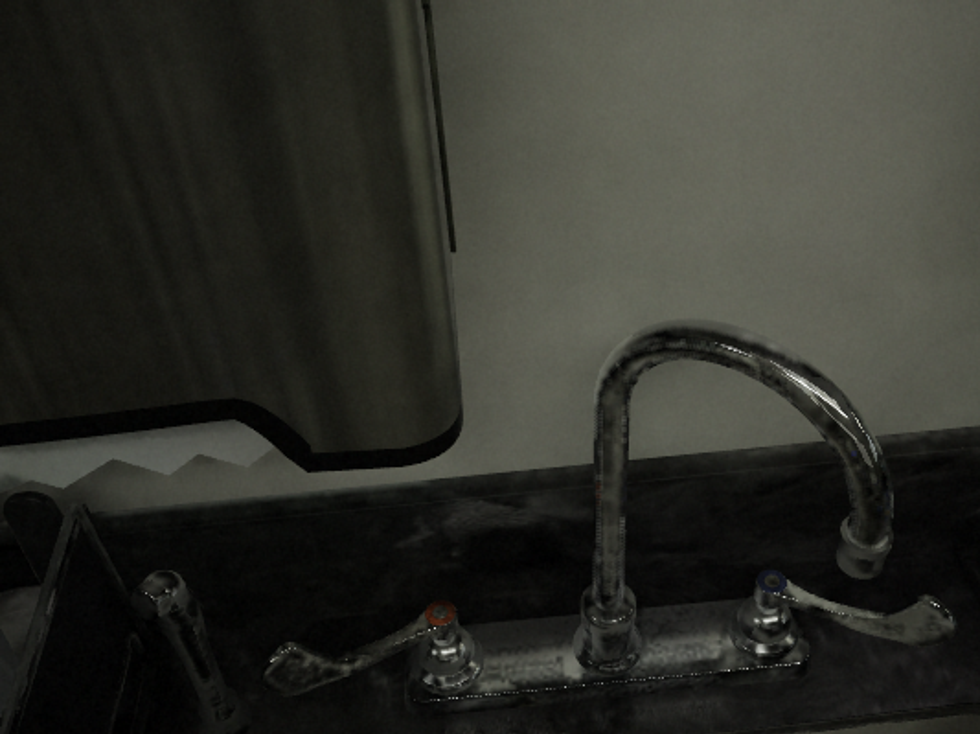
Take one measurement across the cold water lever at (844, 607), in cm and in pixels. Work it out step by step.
True size ≈ 11.8 cm
Opposite edges: (754, 593), (955, 626)
Size in the image = √((955 - 754)² + (626 - 593)²) = 204 px
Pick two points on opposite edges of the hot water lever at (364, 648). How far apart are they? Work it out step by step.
True size ≈ 11.6 cm
Opposite edges: (261, 677), (457, 622)
Size in the image = √((457 - 261)² + (677 - 622)²) = 204 px
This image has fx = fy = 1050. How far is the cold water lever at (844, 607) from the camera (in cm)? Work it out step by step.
Distance = focal length × true size / size in the image = 1050 × 11.8 / 204 = 60.7 cm
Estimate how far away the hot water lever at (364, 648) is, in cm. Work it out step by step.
Distance = focal length × true size / size in the image = 1050 × 11.6 / 204 = 59.7 cm
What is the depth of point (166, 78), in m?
0.254
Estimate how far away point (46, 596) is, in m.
0.504
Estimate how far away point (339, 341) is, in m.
0.317
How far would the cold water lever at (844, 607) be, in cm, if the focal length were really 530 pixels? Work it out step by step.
Distance = focal length × true size / size in the image = 530 × 11.8 / 204 = 30.7 cm
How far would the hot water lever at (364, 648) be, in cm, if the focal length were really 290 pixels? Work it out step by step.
Distance = focal length × true size / size in the image = 290 × 11.6 / 204 = 16.5 cm
